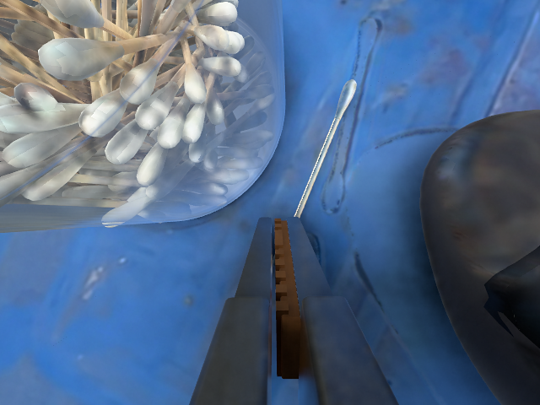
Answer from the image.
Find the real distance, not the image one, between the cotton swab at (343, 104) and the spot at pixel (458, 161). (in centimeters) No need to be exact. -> 4 centimeters.
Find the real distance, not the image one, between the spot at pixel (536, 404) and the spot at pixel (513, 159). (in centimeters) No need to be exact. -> 5 centimeters.
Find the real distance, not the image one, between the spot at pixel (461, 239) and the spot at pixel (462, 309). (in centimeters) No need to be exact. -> 2 centimeters.
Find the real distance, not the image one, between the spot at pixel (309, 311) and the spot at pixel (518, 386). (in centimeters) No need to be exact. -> 6 centimeters.
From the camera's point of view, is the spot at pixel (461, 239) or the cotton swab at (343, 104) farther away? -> The cotton swab at (343, 104).
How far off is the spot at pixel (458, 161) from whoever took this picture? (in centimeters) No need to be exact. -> 5 centimeters.
